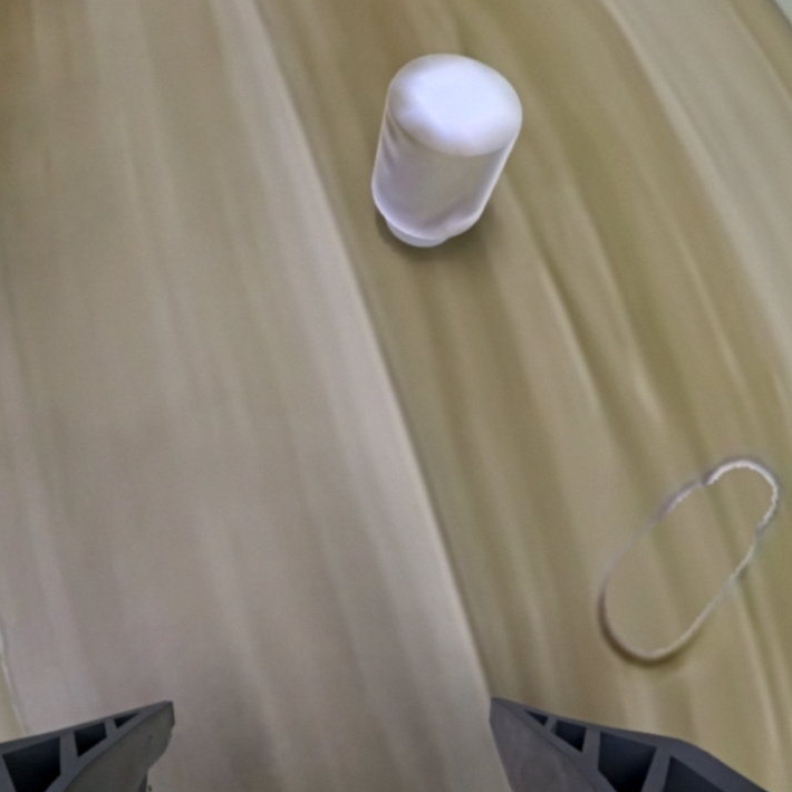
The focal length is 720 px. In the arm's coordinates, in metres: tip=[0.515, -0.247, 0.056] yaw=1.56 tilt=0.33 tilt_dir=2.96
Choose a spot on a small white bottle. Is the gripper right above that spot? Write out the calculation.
Small white bottle: pixel (459, 144)
Where the gripper would land: (320, 672)
Gap right in the image ≈ 0.029 m
Gap up in the image ≈ 0.117 m
Image right, in the arm's axes = (cos(yaw), sin(yaw)) = (cos(1.56), sin(1.56)) = (0.011, 1.000)
Image up, in the arm's axes = (-sin(yaw), cos(yaw)) = (-1.000, 0.011)
Move = gap right · image right + gap up · image up = 0.029 · (0.011, 1.000) + 0.117 · (-1.000, 0.011) = (-0.117, 0.030) m
New position = tip + move = (0.515, -0.247) + (-0.117, 0.030) = (0.398, -0.217) m
Distance to move = √((-0.117)² + 0.030²) = 0.121 m
Lined up (within 0.02 m)? 0.121 ≥ 0.02, so no
